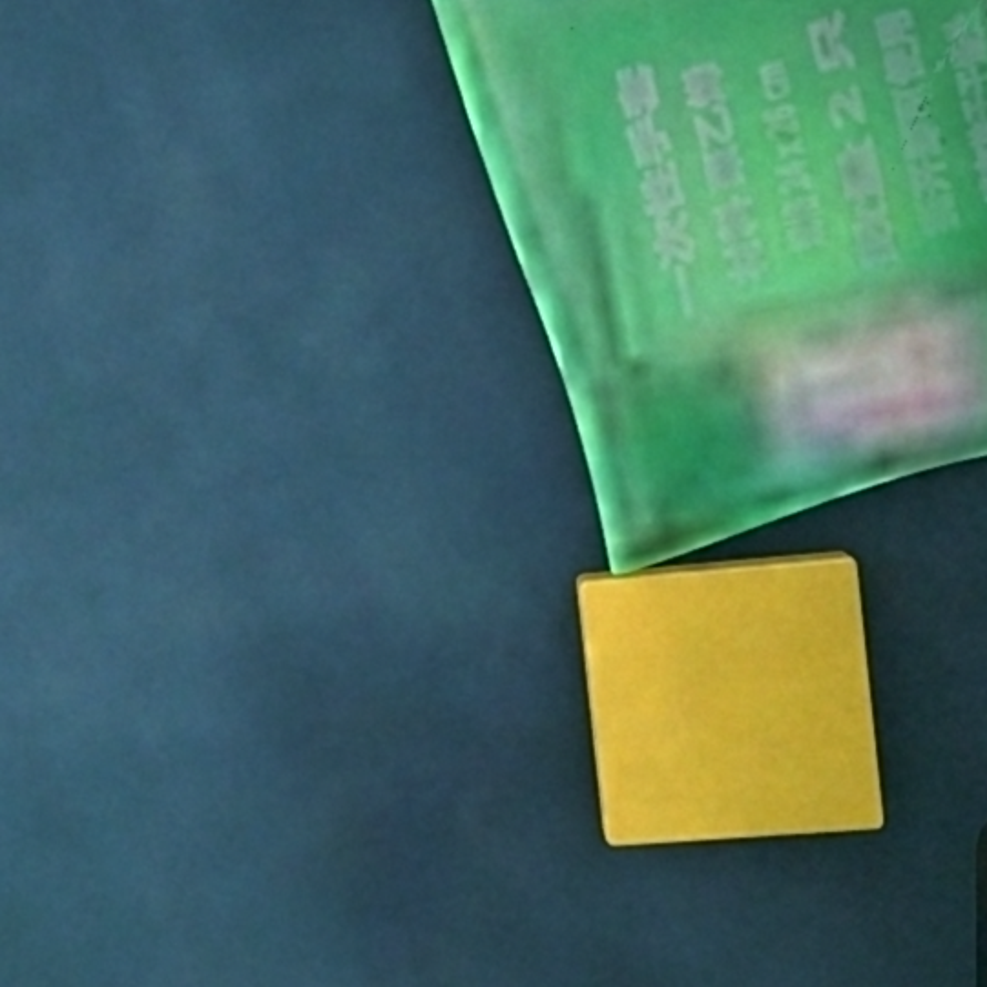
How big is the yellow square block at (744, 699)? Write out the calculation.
Actual size ≈ 3.6 cm
Edges: (591, 713), (870, 688)
Size in pixels = √((870 - 591)² + (713 - 688)²) = 280 px
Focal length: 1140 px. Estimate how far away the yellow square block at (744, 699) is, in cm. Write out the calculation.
Distance = focal length × actual size / size in pixels = 1140 × 3.6 / 280 = 14.7 cm
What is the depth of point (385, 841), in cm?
15.8
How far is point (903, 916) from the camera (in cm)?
15.2
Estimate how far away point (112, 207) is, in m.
0.159
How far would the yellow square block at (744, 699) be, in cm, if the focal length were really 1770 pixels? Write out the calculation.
Distance = focal length × actual size / size in pixels = 1770 × 3.6 / 280 = 22.8 cm
